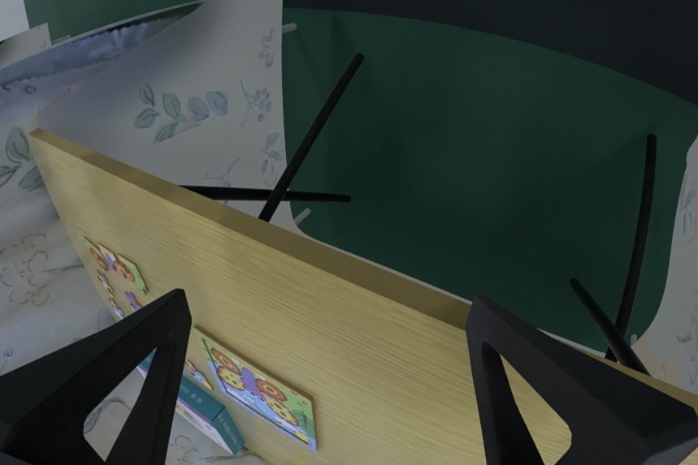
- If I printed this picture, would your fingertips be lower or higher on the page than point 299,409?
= higher
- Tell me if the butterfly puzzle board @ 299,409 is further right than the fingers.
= nope
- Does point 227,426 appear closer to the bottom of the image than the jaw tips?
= yep
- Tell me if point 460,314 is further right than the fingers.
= yep
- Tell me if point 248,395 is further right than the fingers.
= nope
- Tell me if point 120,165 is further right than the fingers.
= nope
